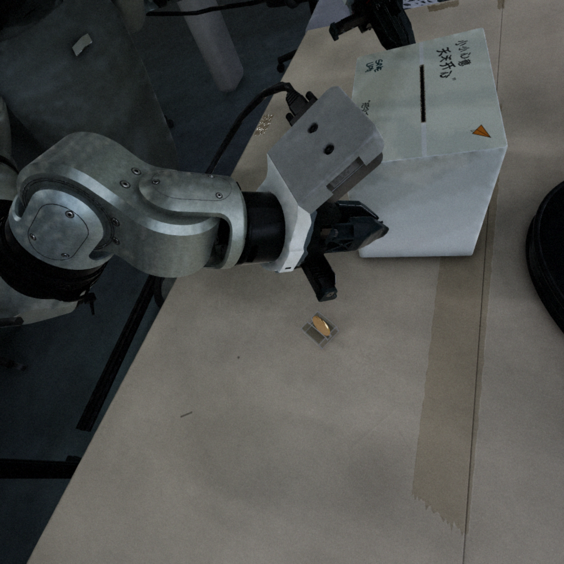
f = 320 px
Q1. Between the point at <316, 302> and the point at <493, 562>, which is further from where the shot was taken?
A1. The point at <316, 302>.

Q2. Compute the depth difference, the point at <456, 170> minus the point at <329, 191>. In cm, please. Round it.
A2. Around 7 cm.

Q3. Now find how far the point at <316, 302> is from the point at <329, 191>. In cm, please. Round it.
A3. Around 21 cm.

Q4. In terms of distance from the camera, by what margin does the point at <484, 559> exceed the point at <20, 324> in cm? Round it.
A4. Around 3 cm.

Q5. Can you estimate how far the point at <20, 324> is from the point at <484, 559> in cm? Round it.
A5. Around 36 cm.

